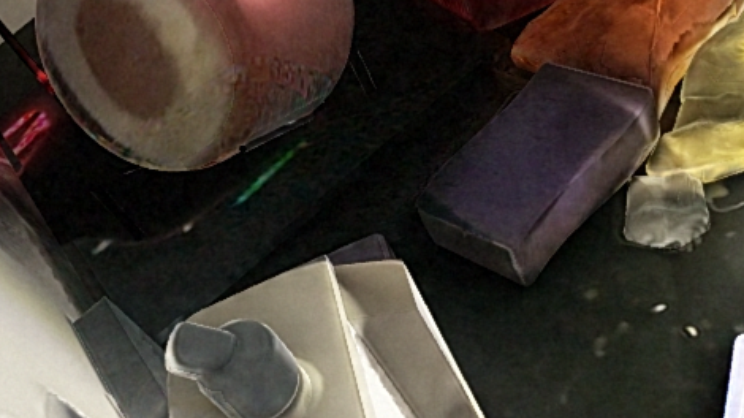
Length of the purple block at <513, 205>?
[A] 17 mm
[B] 122 mm
[C] 33 mm
[D] 63 mm
B
How far does the camera sit from the purple block at <513, 205>?
[A] 428 mm
[B] 50 mm
[C] 209 mm
[D] 102 mm
A
gripper aperture needed for the purple block at <513, 205>?
[A] 17 mm
[B] 74 mm
[C] 155 mm
[D] 36 mm
B
